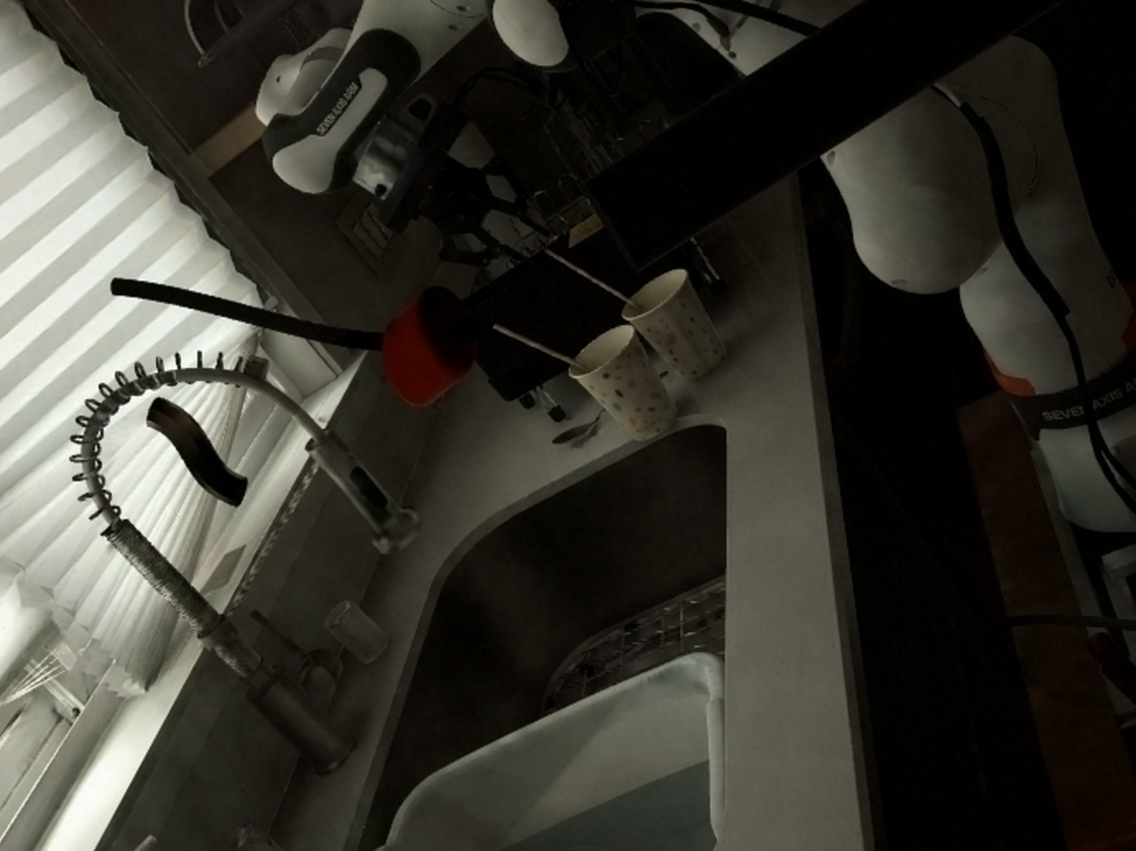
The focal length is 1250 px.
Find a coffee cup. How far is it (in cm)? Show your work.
Pixel: (643, 398)
Endpoints: (592, 341), (672, 421)
Apparent size = sqrt((672 - 592)^2 + (421 - 341)^2) = 113 px
Actual size: about 12.9 cm
Depth = focal length * actual size / apparent size = 1250 * 12.9 / 113 = 142.7 cm
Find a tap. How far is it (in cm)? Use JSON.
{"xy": [377, 501], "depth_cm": 112.3}
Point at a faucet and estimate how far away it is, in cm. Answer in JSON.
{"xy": [324, 748], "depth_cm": 125.1}
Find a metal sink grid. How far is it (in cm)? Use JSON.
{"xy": [589, 669], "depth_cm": 153.4}
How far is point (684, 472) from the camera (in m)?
1.447
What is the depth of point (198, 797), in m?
1.201
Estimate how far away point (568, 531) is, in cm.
151.7
